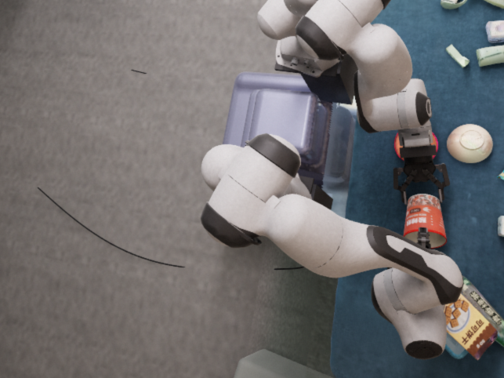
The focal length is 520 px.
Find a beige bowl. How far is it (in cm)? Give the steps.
Location: (470, 150)
Edge pixels: (469, 124), (469, 163)
Size in pixels = 163 - 124 = 39 px
True size ≈ 10.8 cm
Distance = focal length × true size / size in pixels = 520 × 10.8 / 39 = 144.0 cm
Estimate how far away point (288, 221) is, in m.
0.86
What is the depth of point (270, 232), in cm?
88.0
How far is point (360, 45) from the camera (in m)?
1.05
